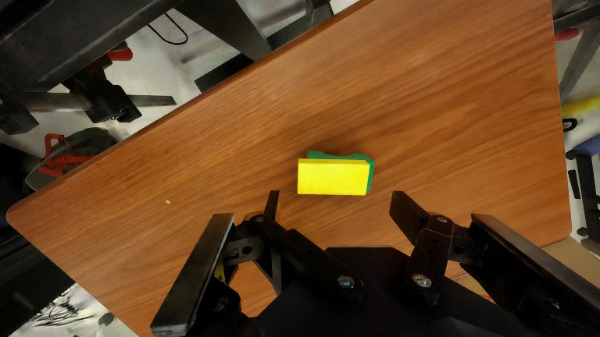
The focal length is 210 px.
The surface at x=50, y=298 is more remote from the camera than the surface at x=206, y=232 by 750 mm.
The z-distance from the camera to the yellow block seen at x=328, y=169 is 175 mm.
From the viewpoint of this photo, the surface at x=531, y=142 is 213 mm away.
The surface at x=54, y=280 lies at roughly 865 mm from the camera.
